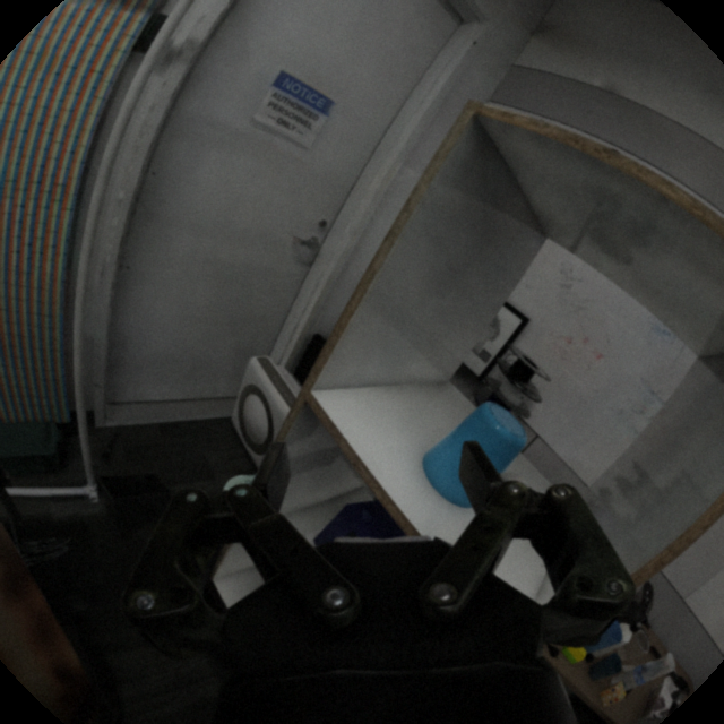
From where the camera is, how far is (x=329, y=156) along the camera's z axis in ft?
3.790

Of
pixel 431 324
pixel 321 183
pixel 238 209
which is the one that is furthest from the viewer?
pixel 321 183

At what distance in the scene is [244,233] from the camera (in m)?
1.185

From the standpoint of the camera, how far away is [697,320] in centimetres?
19.6

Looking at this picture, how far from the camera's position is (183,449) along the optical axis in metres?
1.324

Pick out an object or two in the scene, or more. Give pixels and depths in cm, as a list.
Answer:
- dark open-top container (127,501): 77.6 cm

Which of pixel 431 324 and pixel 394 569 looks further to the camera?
pixel 431 324

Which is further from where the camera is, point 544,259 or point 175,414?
point 175,414

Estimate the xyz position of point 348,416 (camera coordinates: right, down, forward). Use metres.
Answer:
(-0.012, 0.052, 0.305)

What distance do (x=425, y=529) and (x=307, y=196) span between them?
4.390 ft

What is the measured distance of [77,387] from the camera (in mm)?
665

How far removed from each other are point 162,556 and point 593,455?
1332 millimetres

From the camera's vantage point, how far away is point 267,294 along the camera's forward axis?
1467 millimetres

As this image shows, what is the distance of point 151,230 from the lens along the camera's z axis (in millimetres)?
924

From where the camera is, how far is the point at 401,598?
6.6cm

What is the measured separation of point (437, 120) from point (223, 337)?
144.0 centimetres

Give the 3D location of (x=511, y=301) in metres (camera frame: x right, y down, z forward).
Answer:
(0.612, -0.247, 1.208)

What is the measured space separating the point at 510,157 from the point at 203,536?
1.130 ft
